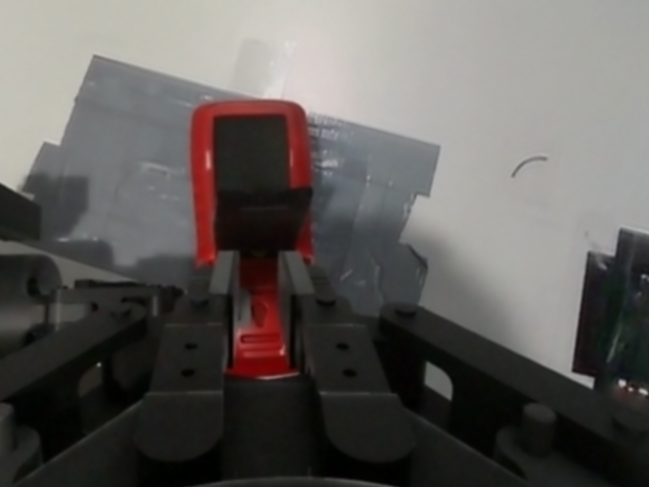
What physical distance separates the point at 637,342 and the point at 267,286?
0.30m

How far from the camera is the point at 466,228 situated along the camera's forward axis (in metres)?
0.44

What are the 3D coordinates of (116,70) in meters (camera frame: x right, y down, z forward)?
(-0.177, -0.147, 0.415)

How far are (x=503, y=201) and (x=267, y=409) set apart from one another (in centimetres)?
39.1

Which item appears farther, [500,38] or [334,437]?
[500,38]

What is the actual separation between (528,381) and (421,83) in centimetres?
38.2

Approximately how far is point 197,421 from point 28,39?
455 millimetres

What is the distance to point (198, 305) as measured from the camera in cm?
12.6

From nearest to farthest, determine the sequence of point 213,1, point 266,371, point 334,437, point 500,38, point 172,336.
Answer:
point 334,437, point 172,336, point 266,371, point 213,1, point 500,38

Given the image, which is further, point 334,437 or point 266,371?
point 266,371

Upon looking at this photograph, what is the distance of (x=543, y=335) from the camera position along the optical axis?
440 millimetres

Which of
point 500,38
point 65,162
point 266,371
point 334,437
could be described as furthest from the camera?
point 500,38

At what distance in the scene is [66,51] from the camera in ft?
1.35

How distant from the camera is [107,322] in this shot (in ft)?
0.38

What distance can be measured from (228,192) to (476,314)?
264mm

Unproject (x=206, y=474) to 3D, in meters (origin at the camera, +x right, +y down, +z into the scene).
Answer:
(-0.016, 0.030, 0.070)

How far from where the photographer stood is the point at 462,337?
12.0 cm

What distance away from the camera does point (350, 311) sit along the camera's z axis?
0.13m

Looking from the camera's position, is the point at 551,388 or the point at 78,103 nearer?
the point at 551,388

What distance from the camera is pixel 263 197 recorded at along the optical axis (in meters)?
0.25

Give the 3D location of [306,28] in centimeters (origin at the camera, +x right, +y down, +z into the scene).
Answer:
(-1.7, -18.6, 44.2)

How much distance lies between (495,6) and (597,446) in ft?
1.49

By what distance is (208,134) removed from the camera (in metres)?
0.33
